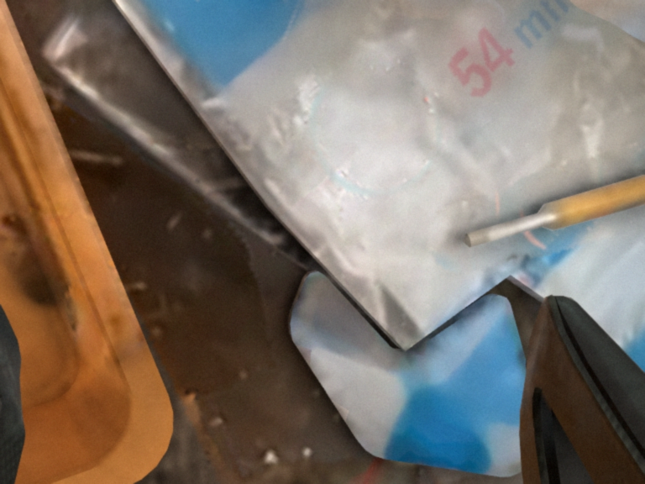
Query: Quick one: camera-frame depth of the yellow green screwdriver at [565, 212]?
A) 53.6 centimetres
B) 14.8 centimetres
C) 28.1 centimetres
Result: C
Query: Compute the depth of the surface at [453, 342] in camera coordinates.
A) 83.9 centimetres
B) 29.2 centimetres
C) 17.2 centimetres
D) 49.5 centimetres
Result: B
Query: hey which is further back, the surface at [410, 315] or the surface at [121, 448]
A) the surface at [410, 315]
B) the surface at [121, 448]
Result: A
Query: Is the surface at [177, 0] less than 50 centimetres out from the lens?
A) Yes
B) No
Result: A
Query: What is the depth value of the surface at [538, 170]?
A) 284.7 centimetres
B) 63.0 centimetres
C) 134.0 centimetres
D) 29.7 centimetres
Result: D
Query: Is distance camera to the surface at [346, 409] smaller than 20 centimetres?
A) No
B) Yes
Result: A
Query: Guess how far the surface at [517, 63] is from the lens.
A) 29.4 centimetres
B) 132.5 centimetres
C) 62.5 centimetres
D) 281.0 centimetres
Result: A
